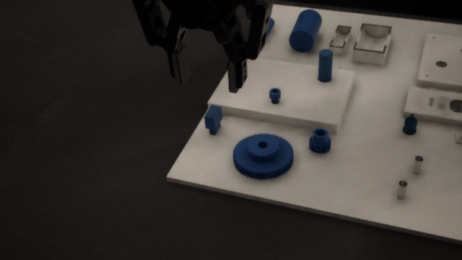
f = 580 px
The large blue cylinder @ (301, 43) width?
Roughly 3.2 cm.
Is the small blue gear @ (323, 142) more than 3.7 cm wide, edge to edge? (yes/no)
No
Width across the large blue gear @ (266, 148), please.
Looks like 6.2 cm.
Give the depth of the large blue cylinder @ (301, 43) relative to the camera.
74.8 cm or so.
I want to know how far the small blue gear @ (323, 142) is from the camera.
Roughly 59.8 cm.
